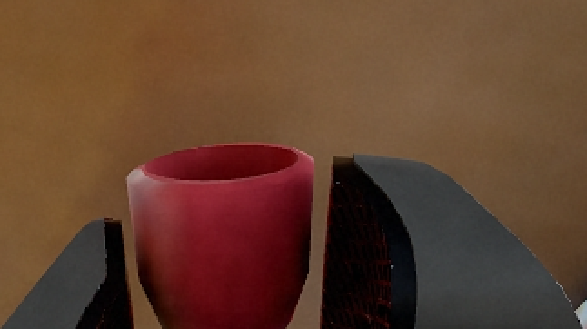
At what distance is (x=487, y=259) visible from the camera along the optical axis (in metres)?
0.09

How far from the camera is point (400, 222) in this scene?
0.09 m

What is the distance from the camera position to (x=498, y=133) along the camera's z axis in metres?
0.21

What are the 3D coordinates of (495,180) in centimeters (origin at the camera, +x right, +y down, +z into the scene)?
(4.8, 0.4, 21.5)

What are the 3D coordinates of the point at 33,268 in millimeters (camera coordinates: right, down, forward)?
(-64, 25, 205)

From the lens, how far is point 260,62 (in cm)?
19.5

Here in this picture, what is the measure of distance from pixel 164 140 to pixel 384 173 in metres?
0.11

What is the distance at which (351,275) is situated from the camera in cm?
10.4

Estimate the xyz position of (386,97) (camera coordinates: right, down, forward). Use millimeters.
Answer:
(21, -15, 203)

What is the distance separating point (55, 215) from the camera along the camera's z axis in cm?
20.1

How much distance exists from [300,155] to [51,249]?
0.350 feet

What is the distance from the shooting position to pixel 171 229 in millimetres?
106

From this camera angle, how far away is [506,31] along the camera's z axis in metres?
0.20

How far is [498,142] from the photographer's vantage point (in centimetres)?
21.2
